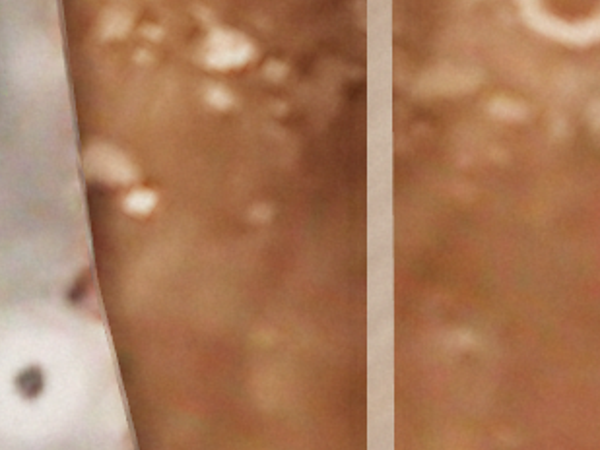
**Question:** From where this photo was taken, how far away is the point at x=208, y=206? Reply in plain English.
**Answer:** It's roughly 195 millimeters from the lens.

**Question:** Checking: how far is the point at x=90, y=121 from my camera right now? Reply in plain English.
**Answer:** I'd say 199 millimeters.

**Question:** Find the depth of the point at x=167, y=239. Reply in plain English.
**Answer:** Maybe 194 millimeters.

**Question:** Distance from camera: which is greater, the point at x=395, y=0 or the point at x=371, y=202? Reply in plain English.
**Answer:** The point at x=395, y=0 is further.

